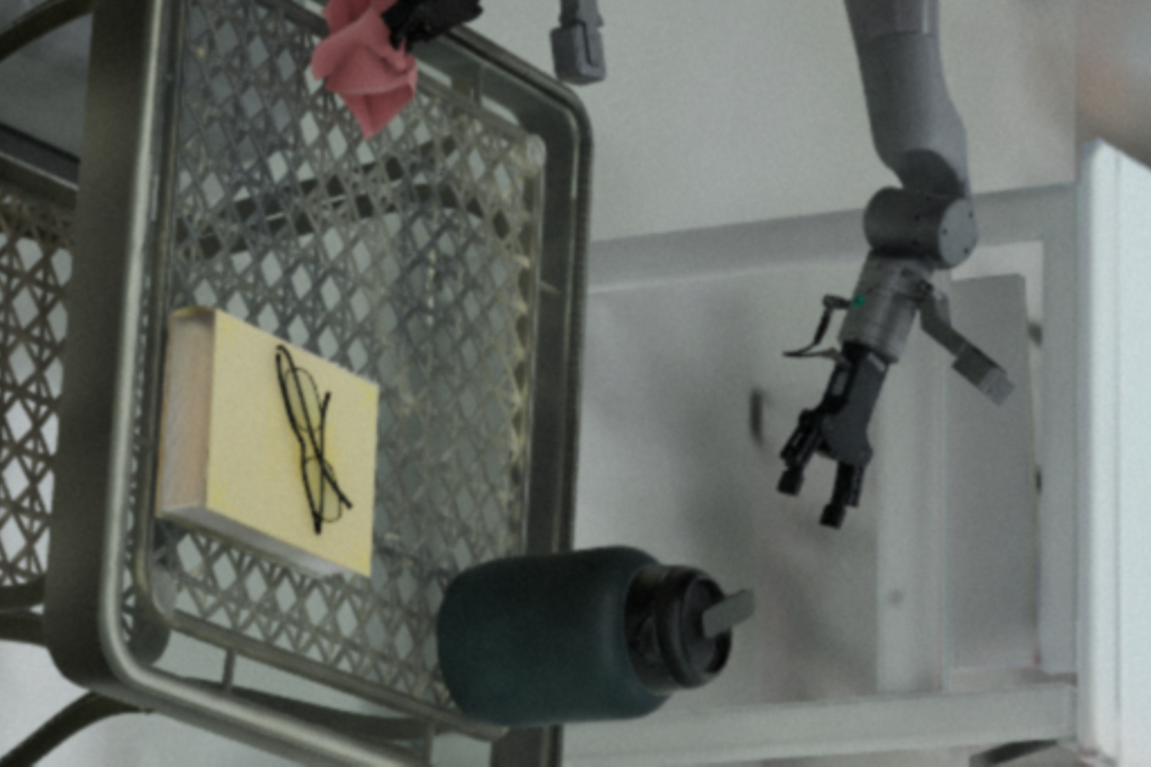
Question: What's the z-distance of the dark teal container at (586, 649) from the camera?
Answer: Approximately 403 cm.

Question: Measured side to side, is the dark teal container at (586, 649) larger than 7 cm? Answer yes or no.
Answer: Yes.

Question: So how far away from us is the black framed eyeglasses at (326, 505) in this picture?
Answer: Approximately 387 cm.

